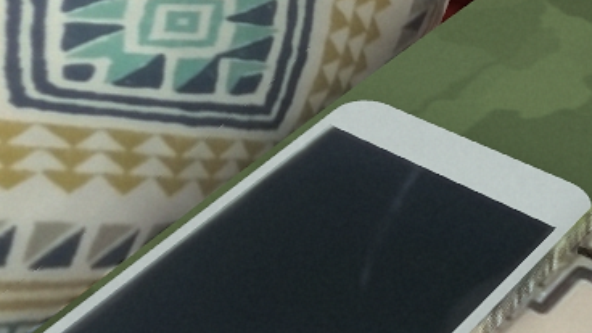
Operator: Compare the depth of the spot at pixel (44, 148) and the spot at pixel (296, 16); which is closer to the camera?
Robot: The spot at pixel (44, 148) is closest.
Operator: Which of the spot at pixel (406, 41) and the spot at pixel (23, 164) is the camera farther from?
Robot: The spot at pixel (406, 41).
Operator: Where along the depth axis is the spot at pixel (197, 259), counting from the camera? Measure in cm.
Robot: The camera is 28.6 centimeters from the spot at pixel (197, 259).
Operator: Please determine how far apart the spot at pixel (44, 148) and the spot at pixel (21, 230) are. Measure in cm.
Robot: Approximately 3.4 centimeters.
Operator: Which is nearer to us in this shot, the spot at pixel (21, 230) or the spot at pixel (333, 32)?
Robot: It looks like the spot at pixel (21, 230) is nearer.
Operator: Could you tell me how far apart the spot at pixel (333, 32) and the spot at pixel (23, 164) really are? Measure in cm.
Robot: Somewhere around 14.8 centimeters.
